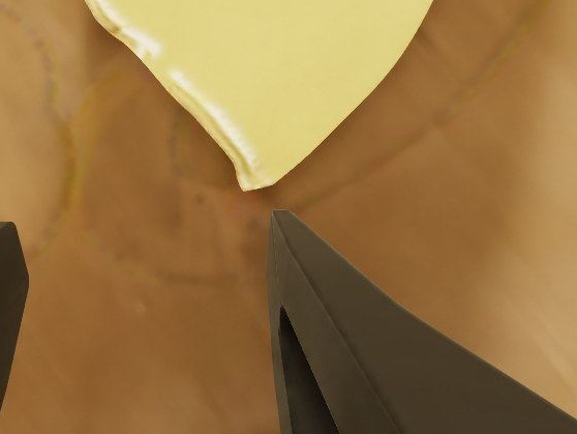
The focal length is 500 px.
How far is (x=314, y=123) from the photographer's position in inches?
5.26

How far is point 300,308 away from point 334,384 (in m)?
0.01

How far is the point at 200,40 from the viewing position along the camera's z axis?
0.13 metres

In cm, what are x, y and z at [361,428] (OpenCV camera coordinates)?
(0.5, 1.6, 4.1)

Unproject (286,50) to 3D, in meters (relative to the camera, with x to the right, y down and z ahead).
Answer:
(-0.001, -0.045, 0.132)

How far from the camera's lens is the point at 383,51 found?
0.437 feet

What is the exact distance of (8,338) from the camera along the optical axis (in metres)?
0.07

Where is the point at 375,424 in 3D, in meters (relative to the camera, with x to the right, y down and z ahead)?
(0.006, 0.014, 0.038)

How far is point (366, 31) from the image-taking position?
0.13 meters

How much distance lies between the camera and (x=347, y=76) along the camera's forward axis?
5.24 inches

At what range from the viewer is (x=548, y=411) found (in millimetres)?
37

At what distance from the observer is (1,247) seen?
7.1cm

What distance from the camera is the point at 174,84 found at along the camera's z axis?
0.430 ft

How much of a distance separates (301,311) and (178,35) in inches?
3.88
